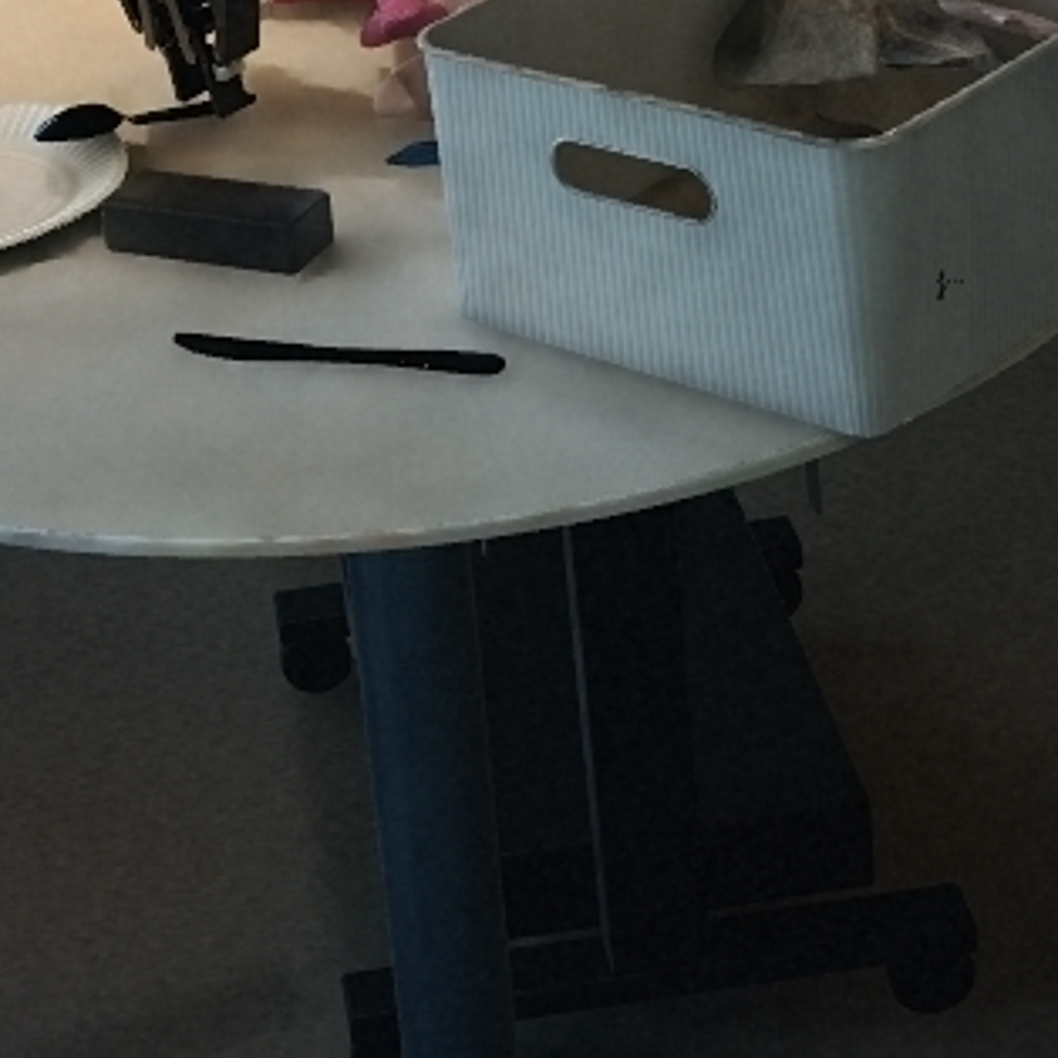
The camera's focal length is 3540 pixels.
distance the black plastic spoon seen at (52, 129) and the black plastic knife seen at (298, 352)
0.32m

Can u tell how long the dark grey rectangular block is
0.13m

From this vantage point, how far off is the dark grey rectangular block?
2.00m

